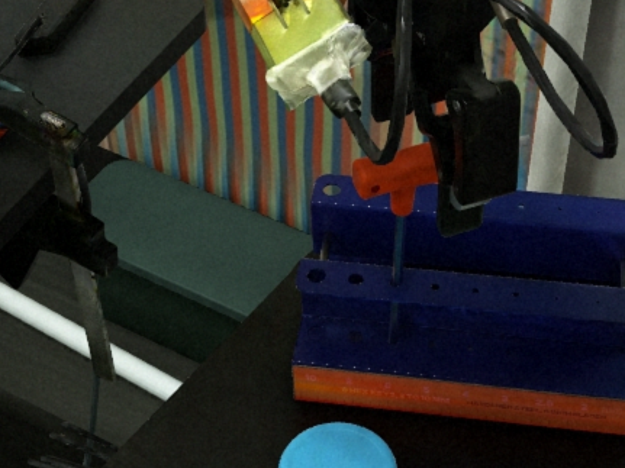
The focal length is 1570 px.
In camera coordinates, the spot at (79, 375) has a depth of 2.17 metres.
The depth of the spot at (264, 219) exceeds that of the spot at (624, 329) by 1.26 metres.
From the viewpoint of this photo, the spot at (241, 362) is 0.92 metres away.
The spot at (258, 112) is at a depth of 2.01 metres.
Along the camera's viewing axis, the spot at (137, 280) is 2.11 metres out.
The spot at (113, 92) has a depth from the camera of 1.07 metres.
